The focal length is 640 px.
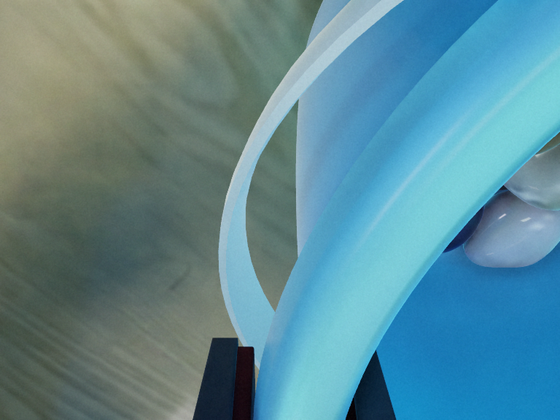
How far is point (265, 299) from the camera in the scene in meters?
0.18

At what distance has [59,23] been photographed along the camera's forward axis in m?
0.23

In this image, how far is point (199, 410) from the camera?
10.3 cm

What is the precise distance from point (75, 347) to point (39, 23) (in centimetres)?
16.0

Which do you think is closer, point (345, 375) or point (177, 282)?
point (345, 375)

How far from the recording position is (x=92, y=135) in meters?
0.26

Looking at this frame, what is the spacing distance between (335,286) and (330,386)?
0.02m

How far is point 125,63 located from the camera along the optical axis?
9.60 inches

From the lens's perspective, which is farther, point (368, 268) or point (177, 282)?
point (177, 282)

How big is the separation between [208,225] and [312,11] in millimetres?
103

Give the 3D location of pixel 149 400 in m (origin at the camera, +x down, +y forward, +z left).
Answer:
(0.101, 0.341, 0.070)

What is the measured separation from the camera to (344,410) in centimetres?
9.4

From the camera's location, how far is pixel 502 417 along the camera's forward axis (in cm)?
22.9

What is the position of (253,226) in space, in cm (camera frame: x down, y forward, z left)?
(0.7, 28.9, 1.2)

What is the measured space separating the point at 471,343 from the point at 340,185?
19.1 centimetres

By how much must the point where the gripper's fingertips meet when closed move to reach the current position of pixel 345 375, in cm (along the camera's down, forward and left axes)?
(-1.2, -3.1, -0.7)

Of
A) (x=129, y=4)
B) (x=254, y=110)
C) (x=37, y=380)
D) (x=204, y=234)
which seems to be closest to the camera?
(x=129, y=4)

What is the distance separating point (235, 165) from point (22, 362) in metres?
0.15

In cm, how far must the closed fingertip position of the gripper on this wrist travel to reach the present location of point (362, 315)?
4.3

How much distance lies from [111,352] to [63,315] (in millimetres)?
32

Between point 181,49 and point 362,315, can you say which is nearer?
point 362,315

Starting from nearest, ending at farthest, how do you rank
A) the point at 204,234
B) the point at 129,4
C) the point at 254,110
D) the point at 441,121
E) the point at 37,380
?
the point at 441,121
the point at 129,4
the point at 254,110
the point at 204,234
the point at 37,380

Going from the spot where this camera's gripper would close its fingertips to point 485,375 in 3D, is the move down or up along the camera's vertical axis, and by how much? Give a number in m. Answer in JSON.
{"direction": "down", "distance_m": 0.028}

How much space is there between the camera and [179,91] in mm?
252

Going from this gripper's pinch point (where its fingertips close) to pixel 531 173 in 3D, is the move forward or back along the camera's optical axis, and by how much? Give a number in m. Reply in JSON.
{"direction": "forward", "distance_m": 0.115}

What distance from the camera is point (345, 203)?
83 mm

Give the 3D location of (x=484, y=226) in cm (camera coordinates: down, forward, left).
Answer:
(0.7, 27.2, -8.7)
